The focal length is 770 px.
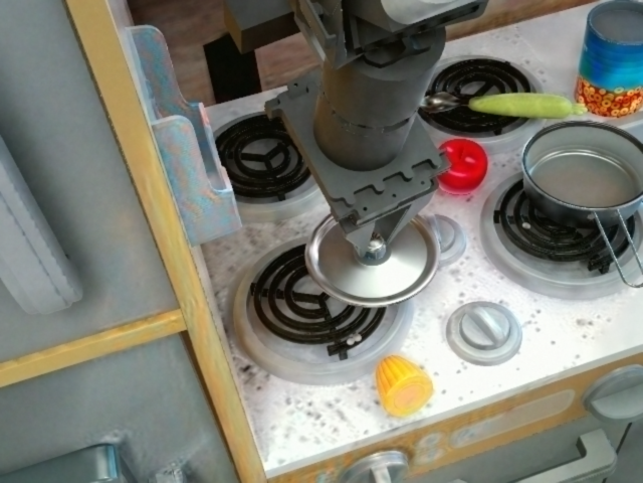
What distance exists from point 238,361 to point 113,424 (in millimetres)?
151

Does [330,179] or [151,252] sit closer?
[151,252]

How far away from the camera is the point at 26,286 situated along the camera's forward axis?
0.296 m

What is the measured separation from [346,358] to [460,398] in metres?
0.084

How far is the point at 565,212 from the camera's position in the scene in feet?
1.909

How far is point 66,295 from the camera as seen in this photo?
311 millimetres

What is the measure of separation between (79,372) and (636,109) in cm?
54.3

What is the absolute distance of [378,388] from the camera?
1.701ft

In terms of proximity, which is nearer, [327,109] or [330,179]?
[327,109]

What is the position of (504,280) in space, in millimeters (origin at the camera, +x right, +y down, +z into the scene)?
(140, 30, 592)

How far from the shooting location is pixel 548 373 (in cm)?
53.7

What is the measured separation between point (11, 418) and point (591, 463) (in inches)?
17.76

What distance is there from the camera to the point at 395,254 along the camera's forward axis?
1.820 ft

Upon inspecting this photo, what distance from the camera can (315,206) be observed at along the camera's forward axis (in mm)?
659

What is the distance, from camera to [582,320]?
0.562 m

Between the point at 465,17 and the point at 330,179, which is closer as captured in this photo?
the point at 465,17

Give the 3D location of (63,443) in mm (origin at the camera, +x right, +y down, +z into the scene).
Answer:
(-141, 110, 423)
